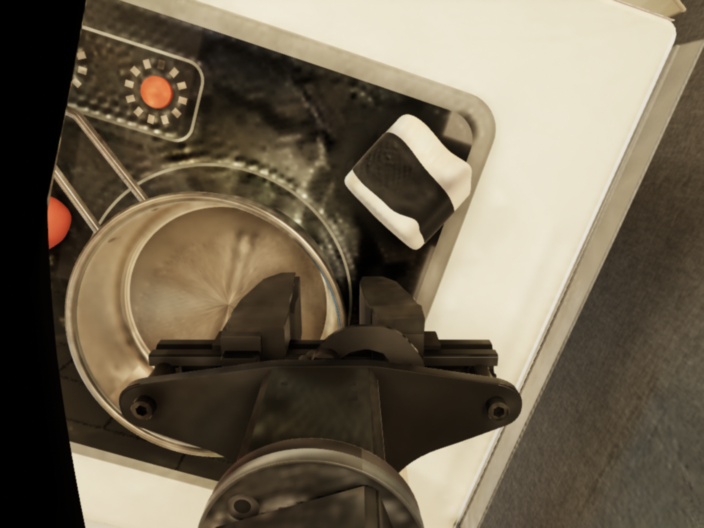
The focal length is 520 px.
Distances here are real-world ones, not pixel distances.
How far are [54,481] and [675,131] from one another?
0.461 meters

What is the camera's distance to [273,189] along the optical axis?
0.198 m

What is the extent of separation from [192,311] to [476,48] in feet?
0.486

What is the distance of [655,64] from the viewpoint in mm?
188

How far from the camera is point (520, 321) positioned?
0.217 m

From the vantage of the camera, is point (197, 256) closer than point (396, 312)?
No

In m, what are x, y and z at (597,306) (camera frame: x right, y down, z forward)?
(0.199, 0.034, 0.422)

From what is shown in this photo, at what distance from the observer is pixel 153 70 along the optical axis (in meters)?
0.187

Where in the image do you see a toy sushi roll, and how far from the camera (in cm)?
(408,169), 16.2 cm

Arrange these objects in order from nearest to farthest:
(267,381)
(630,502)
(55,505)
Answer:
(55,505), (267,381), (630,502)

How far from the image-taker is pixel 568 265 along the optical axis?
0.688 ft

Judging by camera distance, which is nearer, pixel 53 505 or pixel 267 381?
pixel 53 505

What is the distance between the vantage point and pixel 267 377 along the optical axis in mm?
126

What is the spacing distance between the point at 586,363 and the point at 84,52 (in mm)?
396

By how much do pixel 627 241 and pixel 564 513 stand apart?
214 millimetres

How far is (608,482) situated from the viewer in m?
0.358

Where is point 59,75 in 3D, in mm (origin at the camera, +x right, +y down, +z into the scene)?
(-9, -6, 16)

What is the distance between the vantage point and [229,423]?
0.440 feet
